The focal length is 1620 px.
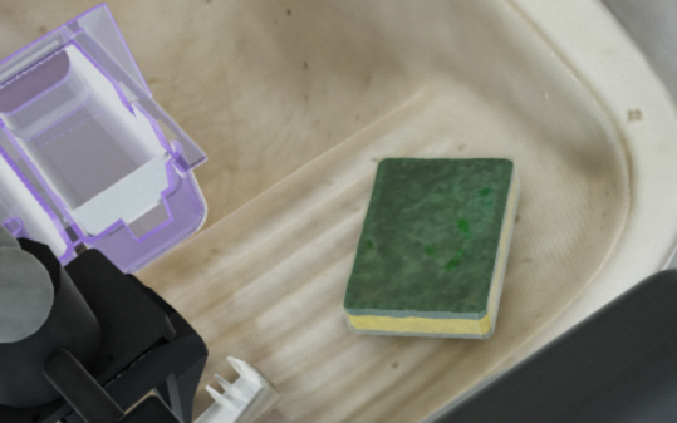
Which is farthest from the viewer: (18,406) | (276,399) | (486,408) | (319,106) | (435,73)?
(319,106)

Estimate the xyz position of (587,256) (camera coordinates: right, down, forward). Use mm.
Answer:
(128, 23, 834)

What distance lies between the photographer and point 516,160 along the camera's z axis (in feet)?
2.914

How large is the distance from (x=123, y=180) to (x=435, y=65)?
0.672 feet

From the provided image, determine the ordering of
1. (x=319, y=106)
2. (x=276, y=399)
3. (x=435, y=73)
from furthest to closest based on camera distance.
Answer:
(x=319, y=106) > (x=435, y=73) > (x=276, y=399)

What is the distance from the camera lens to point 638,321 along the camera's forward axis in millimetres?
312

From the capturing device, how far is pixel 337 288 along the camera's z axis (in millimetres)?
864

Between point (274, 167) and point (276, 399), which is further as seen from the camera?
point (274, 167)

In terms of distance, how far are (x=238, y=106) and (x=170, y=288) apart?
0.280m

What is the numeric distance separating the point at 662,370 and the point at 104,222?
0.703 meters

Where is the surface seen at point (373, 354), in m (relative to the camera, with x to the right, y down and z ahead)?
(0.018, 0.073, 0.831)

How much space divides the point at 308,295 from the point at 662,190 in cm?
19.3

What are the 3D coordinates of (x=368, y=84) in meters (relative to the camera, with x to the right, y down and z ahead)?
(0.019, -0.080, 1.021)

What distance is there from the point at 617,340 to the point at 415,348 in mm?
515

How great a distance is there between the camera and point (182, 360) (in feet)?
2.350

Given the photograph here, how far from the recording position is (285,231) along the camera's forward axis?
2.940 ft

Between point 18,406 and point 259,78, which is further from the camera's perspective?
point 259,78

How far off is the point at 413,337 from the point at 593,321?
0.511 m

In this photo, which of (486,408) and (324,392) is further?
(324,392)

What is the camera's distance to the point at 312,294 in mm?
863

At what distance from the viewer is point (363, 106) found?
1.036m

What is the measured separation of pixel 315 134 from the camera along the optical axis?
1101 millimetres

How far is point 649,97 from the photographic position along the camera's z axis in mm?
825
